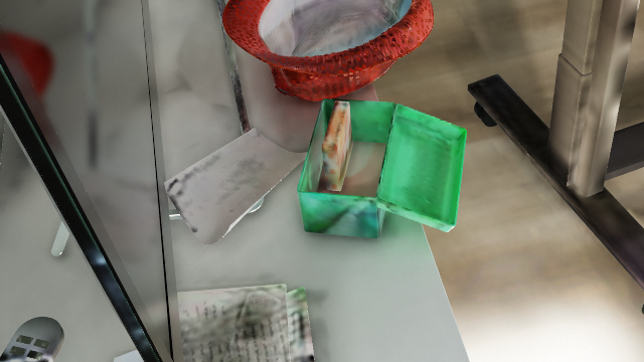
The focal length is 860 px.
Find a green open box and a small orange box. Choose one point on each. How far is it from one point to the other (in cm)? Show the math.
Green open box: at (411, 172), depth ≈ 88.1 cm
Small orange box: at (333, 155), depth ≈ 87.9 cm
Gap across the image ≈ 8.2 cm
Depth gap = 88.1 - 87.9 = 0.2 cm
Straight-line distance = √(gap across the image² + depth gap²) = √(8.2² + 0.2²) = 8.2 cm
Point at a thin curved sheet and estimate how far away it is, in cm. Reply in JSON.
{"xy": [218, 209], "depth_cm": 89.6}
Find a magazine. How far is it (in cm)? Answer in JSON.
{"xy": [299, 349], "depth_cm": 79.2}
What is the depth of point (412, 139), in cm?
91.1
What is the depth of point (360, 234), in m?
0.875
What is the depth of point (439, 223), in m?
0.838
